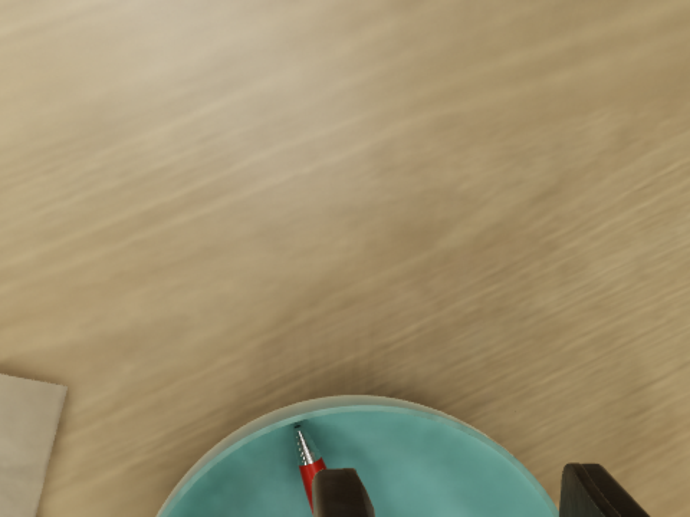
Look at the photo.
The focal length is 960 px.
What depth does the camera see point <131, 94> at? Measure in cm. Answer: I'd say 37.8 centimeters.
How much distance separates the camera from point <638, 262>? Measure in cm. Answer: 42.5 centimeters, roughly.
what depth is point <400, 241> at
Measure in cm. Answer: About 40.6 centimeters from the camera.
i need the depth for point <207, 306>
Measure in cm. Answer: Roughly 39.6 centimeters from the viewpoint.
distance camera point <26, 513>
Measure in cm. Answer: Maybe 39.2 centimeters.
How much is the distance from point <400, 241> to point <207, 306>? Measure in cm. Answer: Close to 8.6 centimeters.
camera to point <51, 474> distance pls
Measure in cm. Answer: About 39.4 centimeters.
